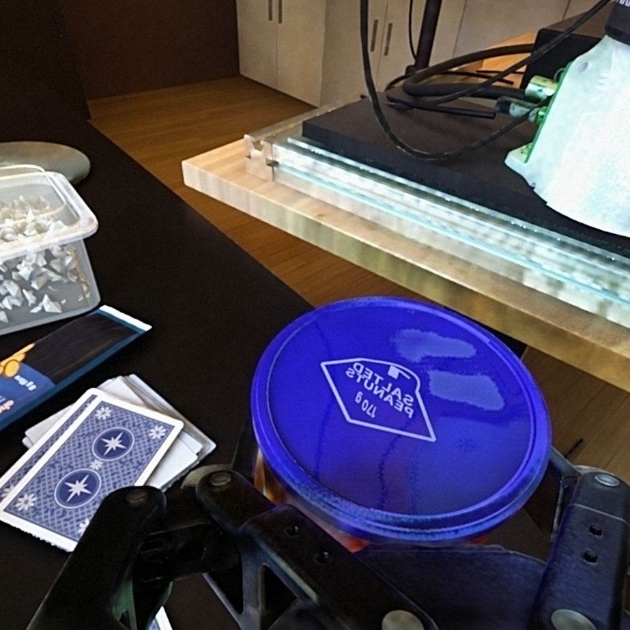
What translation, sideways and vertical only, points the jaws at the clear plastic snack box seen at (19,257)? Use a full sentence. Answer: The alignment correction needed for the clear plastic snack box seen at (19,257) in the tool frame is 232 mm to the left and 48 mm up.
i need the depth for the snack bar wrapper
Use a full sentence. Answer: The snack bar wrapper lies at roughly 292 mm from the camera.
Please say distance from gripper finger tip until the playing card seen at (13,479). Use a full sentence. Answer: From the fingertips, the distance to the playing card seen at (13,479) comes to 210 mm.
Still short of the clear plastic snack box seen at (19,257) after the jaws advance 400 mm straight ahead? Answer: no
Is the snack bar wrapper located at the right of the gripper, in this picture? Answer: no
